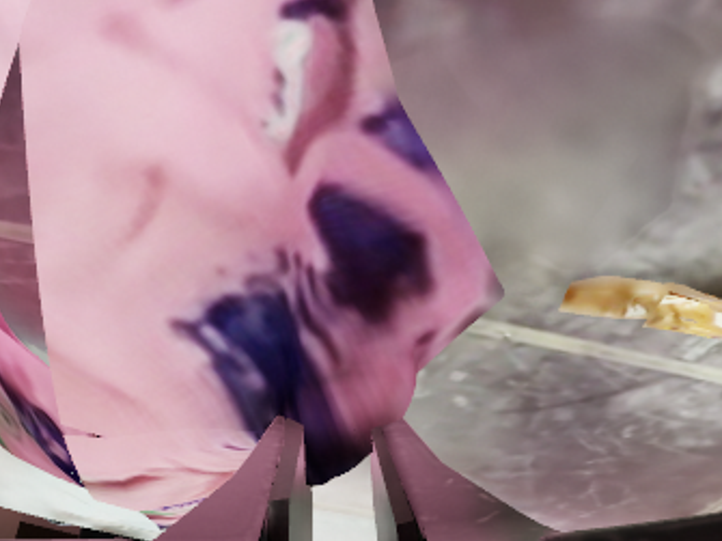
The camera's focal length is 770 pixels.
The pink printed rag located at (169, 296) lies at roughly 0.123 meters from the camera.
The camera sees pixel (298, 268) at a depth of 0.128 meters.
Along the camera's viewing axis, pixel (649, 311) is 0.219 meters out.
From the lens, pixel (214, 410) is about 0.134 meters away.
